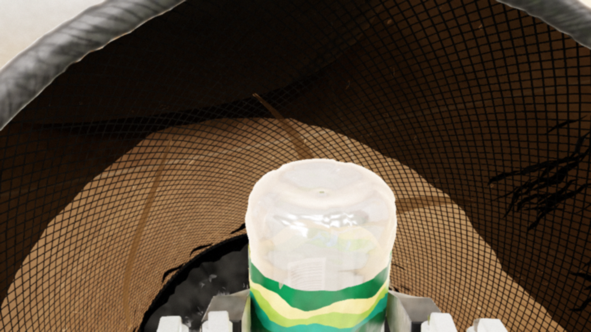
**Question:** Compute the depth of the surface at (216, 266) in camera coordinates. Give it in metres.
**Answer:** 0.341

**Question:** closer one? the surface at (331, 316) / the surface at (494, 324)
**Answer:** surface at (494, 324)

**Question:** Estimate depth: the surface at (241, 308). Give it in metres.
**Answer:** 0.179

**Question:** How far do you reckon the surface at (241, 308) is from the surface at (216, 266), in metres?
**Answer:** 0.166

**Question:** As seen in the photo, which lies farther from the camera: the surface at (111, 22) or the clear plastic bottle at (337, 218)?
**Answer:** clear plastic bottle at (337, 218)

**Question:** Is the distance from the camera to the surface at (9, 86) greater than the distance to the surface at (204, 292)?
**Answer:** No

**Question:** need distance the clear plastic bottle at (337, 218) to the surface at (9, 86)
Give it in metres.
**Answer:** 0.100

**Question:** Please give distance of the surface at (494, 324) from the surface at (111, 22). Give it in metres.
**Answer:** 0.125

